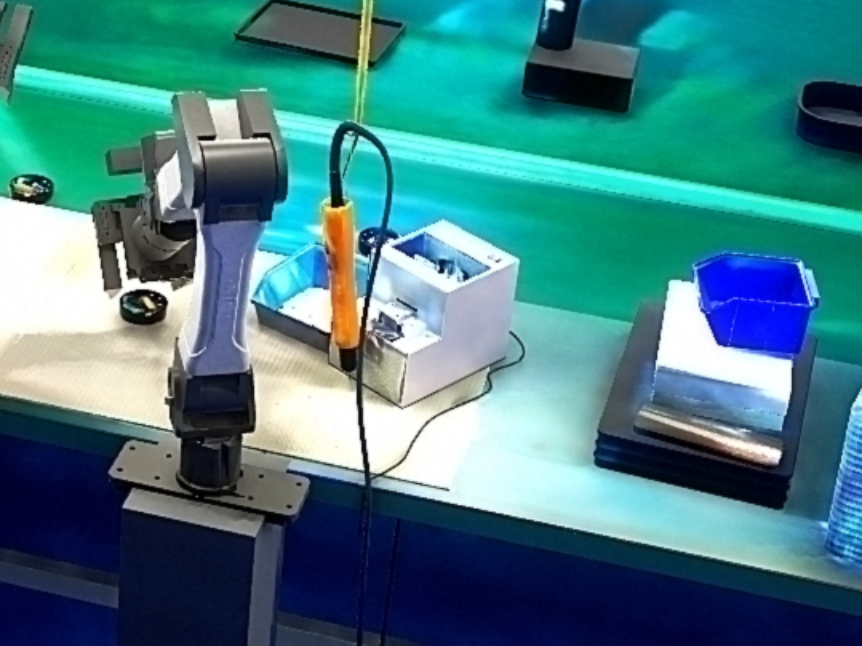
Width of the blue bin @ x=747, y=309 greater than 0.7 feet?
[A] No [B] Yes
A
Depth estimate for the blue bin @ x=747, y=309, please.
[A] 13 feet [B] 7 feet [C] 22 feet
B
